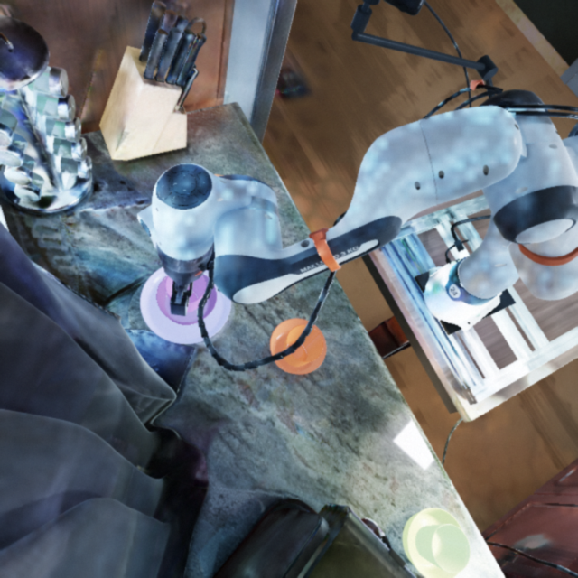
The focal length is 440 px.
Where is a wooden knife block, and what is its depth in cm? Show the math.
Position in the image: (146, 112)
Edge pixels: (127, 47), (151, 154)
Span in pixels = sqrt((151 - 127)^2 + (154 - 47)^2) = 110 px
True span ≈ 23.1 cm
Depth = focal length * true span / span in pixels = 440 * 23.1 / 110 = 92.4 cm
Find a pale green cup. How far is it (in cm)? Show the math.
Position in the image: (454, 545)
Edge pixels: (416, 548), (470, 548)
Span in pixels = 470 - 416 = 54 px
True span ≈ 9.7 cm
Depth = focal length * true span / span in pixels = 440 * 9.7 / 54 = 79.0 cm
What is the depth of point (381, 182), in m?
0.537
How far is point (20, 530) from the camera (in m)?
0.220
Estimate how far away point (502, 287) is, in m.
0.974
